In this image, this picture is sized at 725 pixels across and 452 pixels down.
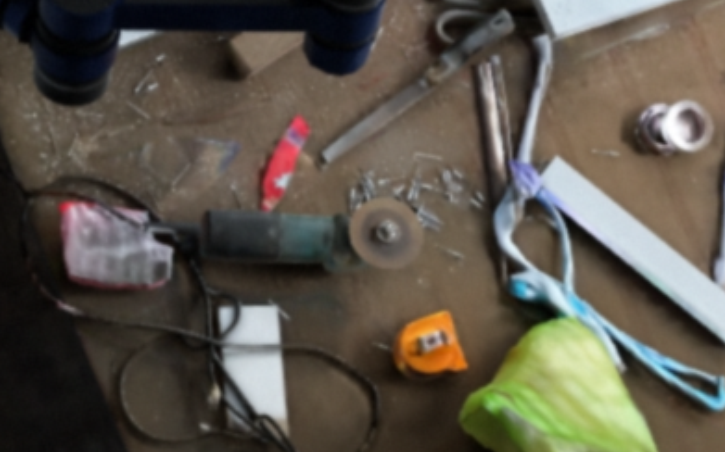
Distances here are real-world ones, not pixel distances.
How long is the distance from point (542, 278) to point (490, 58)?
0.958 feet

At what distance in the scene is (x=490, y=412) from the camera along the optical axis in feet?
14.33

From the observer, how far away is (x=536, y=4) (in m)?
4.62

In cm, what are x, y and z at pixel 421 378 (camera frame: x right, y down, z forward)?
(7.2, 18.5, 448.6)

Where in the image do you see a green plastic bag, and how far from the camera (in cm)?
[572, 404], 446.1 cm

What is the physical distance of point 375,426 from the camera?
4462 millimetres

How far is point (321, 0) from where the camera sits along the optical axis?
392.5 cm

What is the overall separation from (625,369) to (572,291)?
4.59 inches

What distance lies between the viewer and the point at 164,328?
4405 millimetres

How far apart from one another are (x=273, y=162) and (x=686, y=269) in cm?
53.6

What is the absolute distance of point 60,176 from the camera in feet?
14.59

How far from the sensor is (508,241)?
4560 mm

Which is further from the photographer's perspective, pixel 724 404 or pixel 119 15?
pixel 724 404

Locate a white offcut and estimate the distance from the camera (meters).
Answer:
[659,256], 4.598 meters

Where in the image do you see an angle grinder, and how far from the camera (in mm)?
[342,234], 4453 mm

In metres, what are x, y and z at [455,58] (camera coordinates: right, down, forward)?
(0.115, -0.208, 4.592)

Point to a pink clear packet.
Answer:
[134,258]

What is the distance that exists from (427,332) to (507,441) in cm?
17.6

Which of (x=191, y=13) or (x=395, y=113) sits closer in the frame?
(x=191, y=13)

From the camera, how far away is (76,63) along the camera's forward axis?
154.99 inches

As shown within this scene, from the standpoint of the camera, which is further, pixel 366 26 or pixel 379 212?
pixel 379 212
